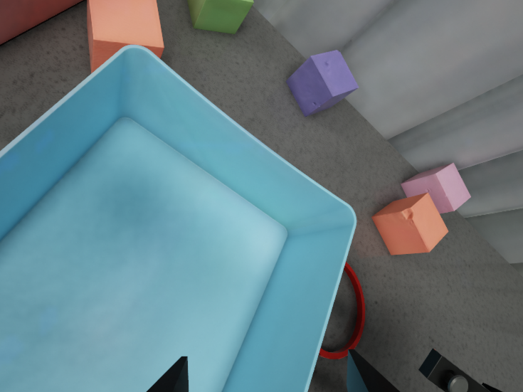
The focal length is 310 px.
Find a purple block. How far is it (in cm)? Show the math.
Pixel: (333, 77)
Endpoints: (294, 95), (348, 66)
Span in pixels = √((348 - 294)² + (95 - 66)²) = 61 px
Real span ≈ 8.4 cm
Distance = focal length · real span / span in pixels = 310 · 8.4 / 61 = 42.7 cm
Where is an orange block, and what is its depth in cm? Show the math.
Pixel: (418, 233)
Endpoints: (383, 241), (438, 212)
Span in pixels = √((438 - 383)² + (241 - 212)²) = 62 px
Real span ≈ 8.3 cm
Distance = focal length · real span / span in pixels = 310 · 8.3 / 62 = 41.5 cm
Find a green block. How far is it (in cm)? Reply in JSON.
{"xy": [215, 1], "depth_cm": 36.5}
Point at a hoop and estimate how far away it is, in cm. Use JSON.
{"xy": [360, 323], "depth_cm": 37.0}
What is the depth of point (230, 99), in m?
0.392
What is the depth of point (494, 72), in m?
0.375
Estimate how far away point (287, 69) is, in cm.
46.0
